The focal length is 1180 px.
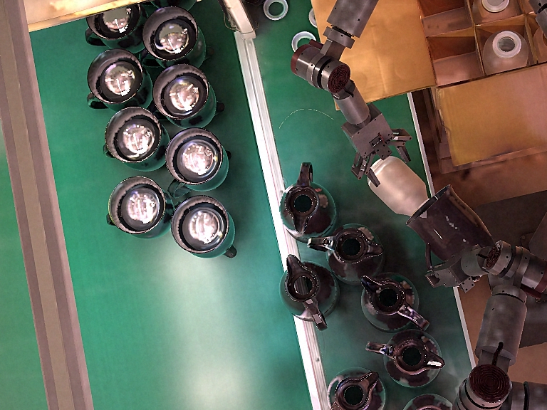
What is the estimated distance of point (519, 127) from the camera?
2.544 m

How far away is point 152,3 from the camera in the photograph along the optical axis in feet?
9.010

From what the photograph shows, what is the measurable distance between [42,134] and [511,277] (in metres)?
0.878

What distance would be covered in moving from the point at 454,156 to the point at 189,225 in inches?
23.55

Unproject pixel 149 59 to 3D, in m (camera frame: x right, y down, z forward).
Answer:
(-0.296, -0.347, 2.803)

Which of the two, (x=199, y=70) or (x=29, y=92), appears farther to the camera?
(x=199, y=70)

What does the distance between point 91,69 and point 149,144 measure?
222 mm

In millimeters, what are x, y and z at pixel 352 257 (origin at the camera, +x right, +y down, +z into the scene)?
(170, 112, 2517)

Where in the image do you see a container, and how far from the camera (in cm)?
[124, 75], 265.2 cm

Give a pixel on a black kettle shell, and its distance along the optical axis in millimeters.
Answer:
[447, 220], 2470 millimeters

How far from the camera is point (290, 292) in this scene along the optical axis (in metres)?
2.520

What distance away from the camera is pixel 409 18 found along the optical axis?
8.227 ft

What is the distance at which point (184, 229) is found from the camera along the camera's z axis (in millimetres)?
2587

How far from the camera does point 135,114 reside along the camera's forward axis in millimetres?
2671

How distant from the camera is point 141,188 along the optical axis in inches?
103.09

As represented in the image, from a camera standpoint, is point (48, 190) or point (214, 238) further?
point (214, 238)

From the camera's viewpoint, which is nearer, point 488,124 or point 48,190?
point 48,190

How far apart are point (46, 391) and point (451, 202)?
0.968 m

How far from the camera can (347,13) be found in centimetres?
225.2
